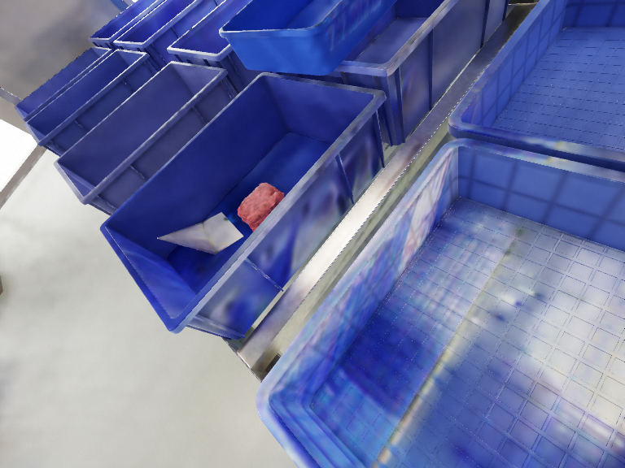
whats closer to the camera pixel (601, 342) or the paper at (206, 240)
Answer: Pixel (601, 342).
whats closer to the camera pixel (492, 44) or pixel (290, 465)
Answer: Pixel (492, 44).
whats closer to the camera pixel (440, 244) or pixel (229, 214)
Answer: Pixel (440, 244).
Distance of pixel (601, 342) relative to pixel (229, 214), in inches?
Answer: 26.4 inches.
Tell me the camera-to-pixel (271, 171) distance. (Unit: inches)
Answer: 29.1 inches.
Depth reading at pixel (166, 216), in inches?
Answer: 26.4 inches.
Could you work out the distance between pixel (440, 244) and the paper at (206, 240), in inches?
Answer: 19.4 inches.
